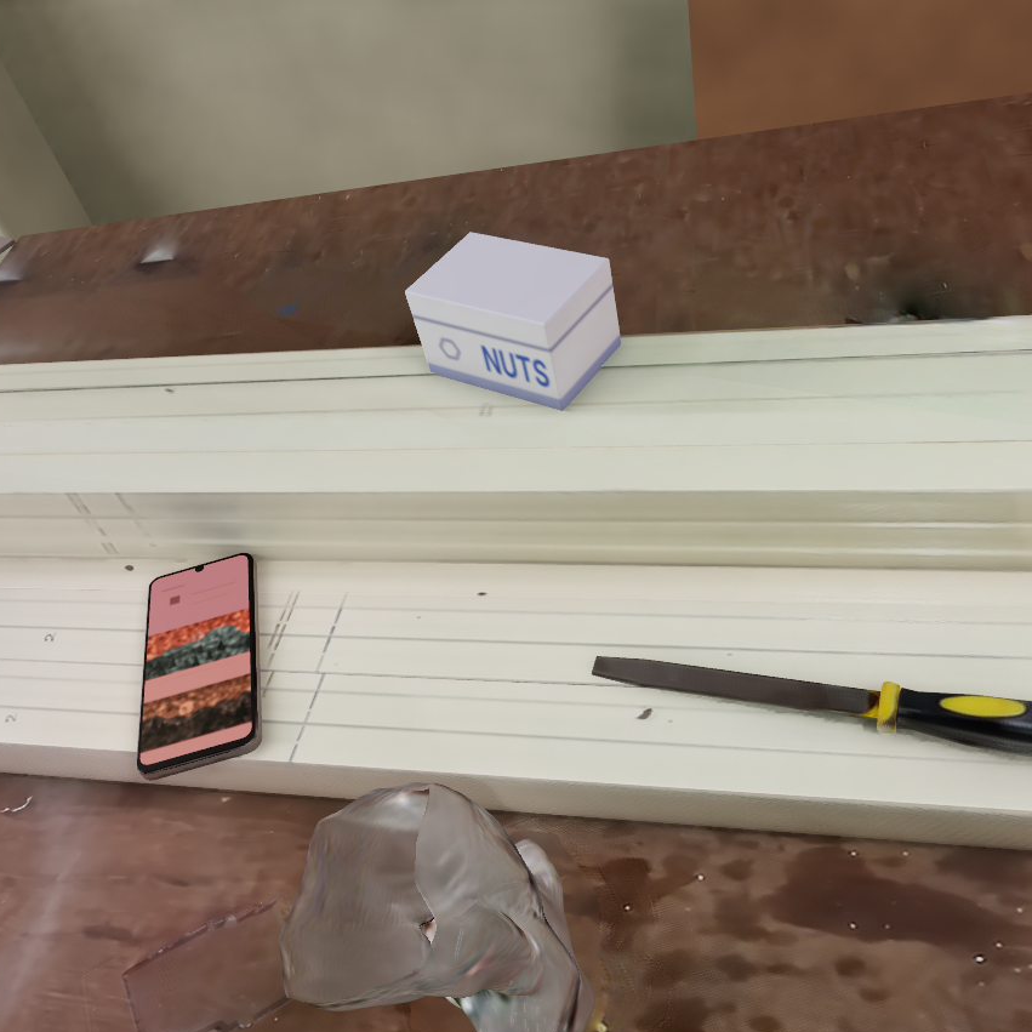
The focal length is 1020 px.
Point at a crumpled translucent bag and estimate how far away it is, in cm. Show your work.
Pixel: (393, 861)
Opposite edges: (305, 865), (592, 990)
Apparent span = √((592 - 305)² + (990 - 865)²) = 313 px
True span ≈ 14.8 cm
Distance = focal length · true span / apparent span = 1020 · 14.8 / 313 = 48.2 cm
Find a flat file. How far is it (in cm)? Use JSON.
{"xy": [1025, 728], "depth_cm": 49.4}
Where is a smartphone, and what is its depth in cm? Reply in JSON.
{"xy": [198, 621], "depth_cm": 66.7}
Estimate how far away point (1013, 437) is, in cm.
64.5
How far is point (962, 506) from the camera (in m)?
0.551
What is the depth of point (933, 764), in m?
0.514
